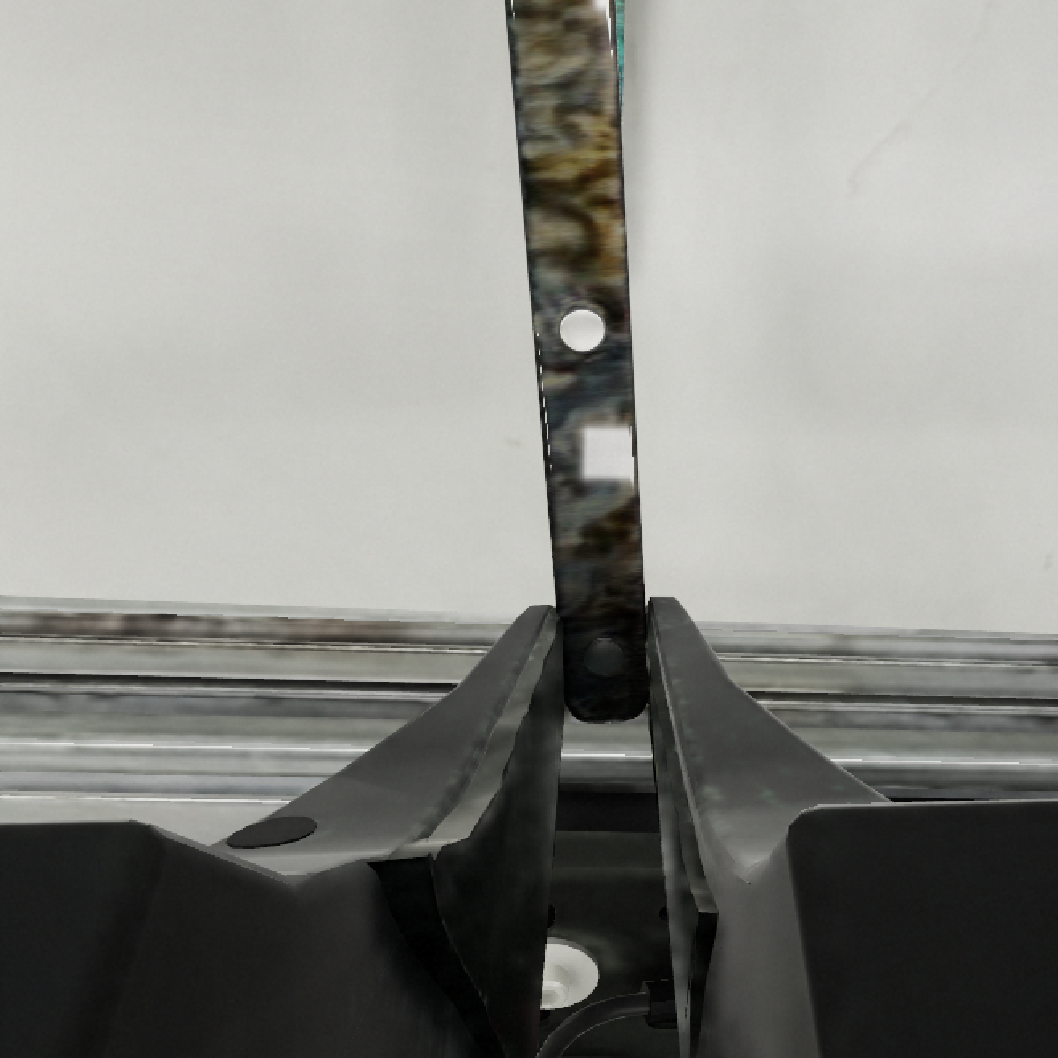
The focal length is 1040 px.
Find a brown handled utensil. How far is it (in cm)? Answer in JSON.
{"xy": [570, 32], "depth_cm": 11.2}
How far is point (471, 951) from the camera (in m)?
0.075
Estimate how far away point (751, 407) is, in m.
0.207
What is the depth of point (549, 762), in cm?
12.6
